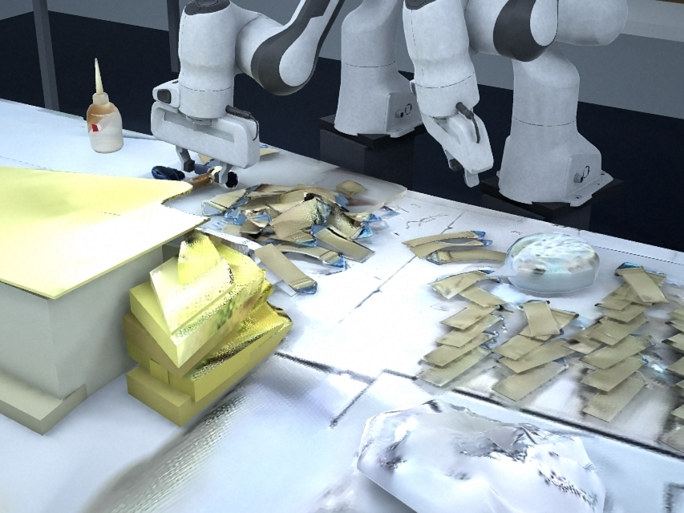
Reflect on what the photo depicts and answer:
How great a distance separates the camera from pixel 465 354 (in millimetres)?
1456

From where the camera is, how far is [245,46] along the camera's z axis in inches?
66.84

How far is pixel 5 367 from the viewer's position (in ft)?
4.524

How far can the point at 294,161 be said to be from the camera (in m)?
2.074

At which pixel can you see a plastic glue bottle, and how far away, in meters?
[106, 121], 2.094 meters

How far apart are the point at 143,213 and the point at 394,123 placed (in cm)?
85.8

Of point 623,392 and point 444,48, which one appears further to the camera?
point 444,48

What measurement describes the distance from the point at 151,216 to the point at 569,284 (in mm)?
613

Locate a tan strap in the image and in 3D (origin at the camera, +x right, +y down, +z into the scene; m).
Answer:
(453, 338), at (0.153, 0.113, 1.489)

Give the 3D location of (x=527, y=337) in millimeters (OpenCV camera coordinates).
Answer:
(255, 112, 1494)

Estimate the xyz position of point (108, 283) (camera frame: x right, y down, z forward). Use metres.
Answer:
(-0.290, 0.033, 1.354)

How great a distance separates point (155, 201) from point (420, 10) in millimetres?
458

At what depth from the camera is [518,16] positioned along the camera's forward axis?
58.49 inches

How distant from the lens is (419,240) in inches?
69.67

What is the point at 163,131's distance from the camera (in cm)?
180.7

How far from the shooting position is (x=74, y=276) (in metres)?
1.293

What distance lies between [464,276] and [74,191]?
0.593m

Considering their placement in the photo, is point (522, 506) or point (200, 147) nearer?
point (522, 506)

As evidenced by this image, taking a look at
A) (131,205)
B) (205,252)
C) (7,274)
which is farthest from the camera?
(131,205)
